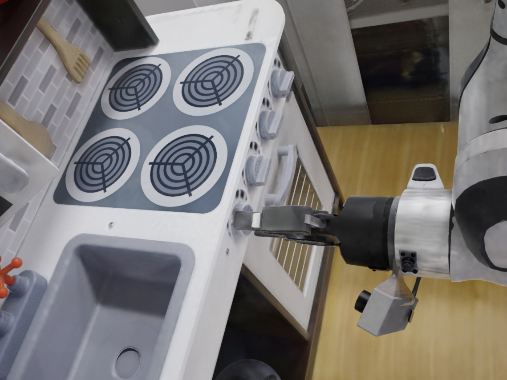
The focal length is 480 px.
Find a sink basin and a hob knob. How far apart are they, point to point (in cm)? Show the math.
Sink basin: at (89, 340), depth ~ 59.2 cm
Hob knob: at (258, 179), depth ~ 59.4 cm
Difference across the image ~ 28.8 cm
Depth difference = 59.4 - 59.2 = 0.2 cm
Distance = sqrt(difference across the image**2 + depth difference**2) = sqrt(28.8**2 + 0.2**2) = 28.8 cm
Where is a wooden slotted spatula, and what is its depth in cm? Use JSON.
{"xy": [71, 58], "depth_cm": 67.9}
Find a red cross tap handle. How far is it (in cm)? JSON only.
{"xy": [3, 293], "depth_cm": 50.9}
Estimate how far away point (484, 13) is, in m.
0.926
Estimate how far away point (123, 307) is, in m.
0.597
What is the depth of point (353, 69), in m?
1.133
